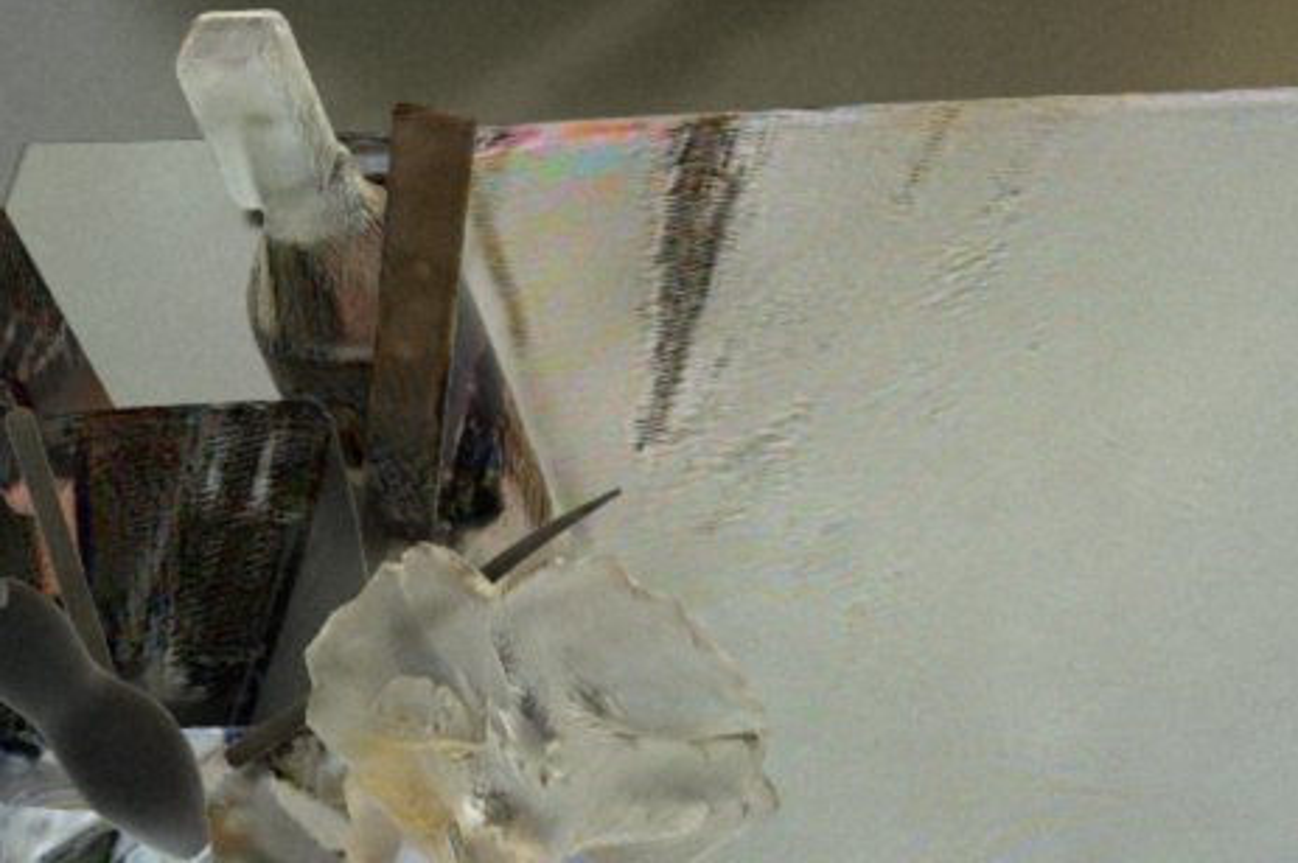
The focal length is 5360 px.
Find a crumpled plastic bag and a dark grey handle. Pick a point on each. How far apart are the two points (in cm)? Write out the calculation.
Crumpled plastic bag: pixel (562, 687), depth ≈ 124.0 cm
Dark grey handle: pixel (93, 727), depth ≈ 121.1 cm
Offset in the image plane ≈ 10.5 cm
Depth offset = 124.0 - 121.1 = 2.9 cm
Total distance = √(offset in the image plane² + depth offset²) = √(10.5² + 2.9²) = 10.9 cm
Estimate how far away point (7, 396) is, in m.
1.430
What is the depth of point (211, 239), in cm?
170.8
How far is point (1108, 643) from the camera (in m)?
1.502
